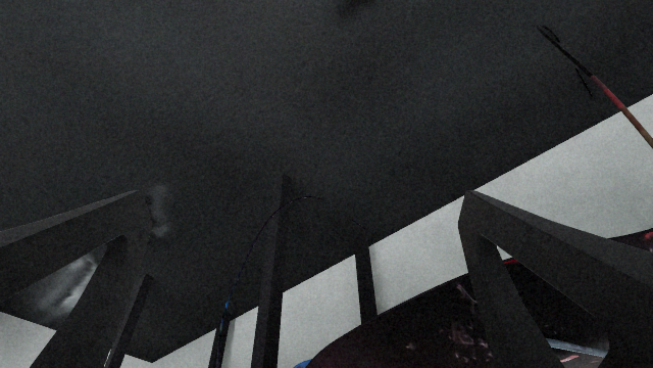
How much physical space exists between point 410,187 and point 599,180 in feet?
1.74

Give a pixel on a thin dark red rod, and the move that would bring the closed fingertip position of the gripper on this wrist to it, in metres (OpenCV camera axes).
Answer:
(616, 101), offset (0.304, -0.092, 0.266)

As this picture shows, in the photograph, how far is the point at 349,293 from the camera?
143.6 cm

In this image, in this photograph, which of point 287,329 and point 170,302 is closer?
point 287,329

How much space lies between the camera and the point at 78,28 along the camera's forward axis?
92.0 centimetres

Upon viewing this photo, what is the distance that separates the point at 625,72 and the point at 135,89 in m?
1.34

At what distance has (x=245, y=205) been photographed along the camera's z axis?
134.2 centimetres

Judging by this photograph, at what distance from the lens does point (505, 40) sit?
95.8 cm

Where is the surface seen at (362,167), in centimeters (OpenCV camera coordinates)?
(11.9, -5.5, 123.1)

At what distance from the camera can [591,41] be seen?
3.161ft

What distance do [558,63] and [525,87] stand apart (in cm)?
9.3

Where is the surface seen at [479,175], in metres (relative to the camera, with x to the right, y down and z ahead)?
(0.513, -0.029, 1.263)

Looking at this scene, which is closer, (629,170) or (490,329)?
(490,329)

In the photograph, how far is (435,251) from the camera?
127.4 cm

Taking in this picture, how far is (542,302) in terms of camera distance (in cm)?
35.7

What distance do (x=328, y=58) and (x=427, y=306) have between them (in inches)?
29.13

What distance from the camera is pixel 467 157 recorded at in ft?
3.98

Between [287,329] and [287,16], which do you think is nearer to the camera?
[287,16]
